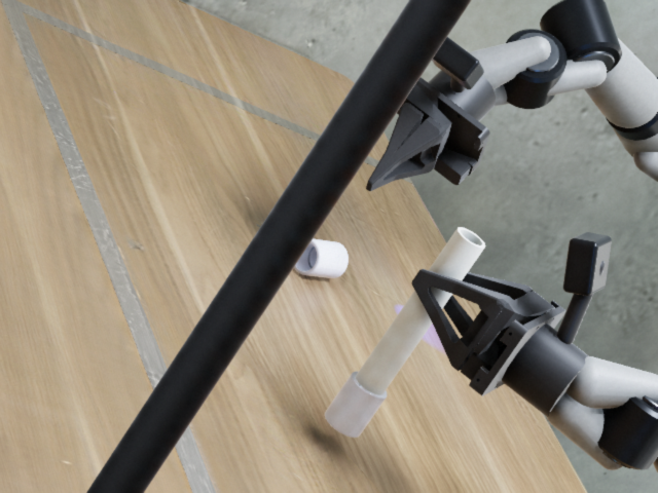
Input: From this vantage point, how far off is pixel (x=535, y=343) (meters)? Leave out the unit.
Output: 2.00
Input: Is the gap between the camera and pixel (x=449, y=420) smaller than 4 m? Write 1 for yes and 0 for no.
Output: 1
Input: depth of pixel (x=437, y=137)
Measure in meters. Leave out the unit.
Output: 2.30
